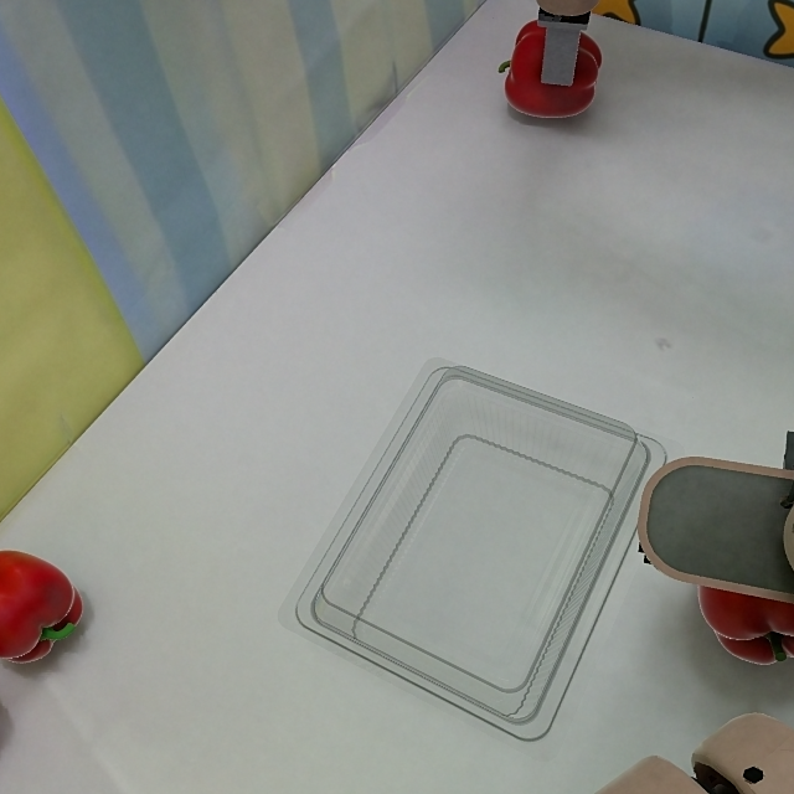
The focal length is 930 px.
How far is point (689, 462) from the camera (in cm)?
39.4
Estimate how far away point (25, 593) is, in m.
0.617
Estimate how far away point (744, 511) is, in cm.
38.4
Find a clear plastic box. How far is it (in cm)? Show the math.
Location: (496, 566)
Edge pixels: (411, 694), (565, 402)
Apparent size = √((565 − 411)² + (694 − 402)²) = 330 px
True size ≈ 20.7 cm
Depth = focal length × true size ÷ apparent size = 930 × 20.7 ÷ 330 = 58.3 cm
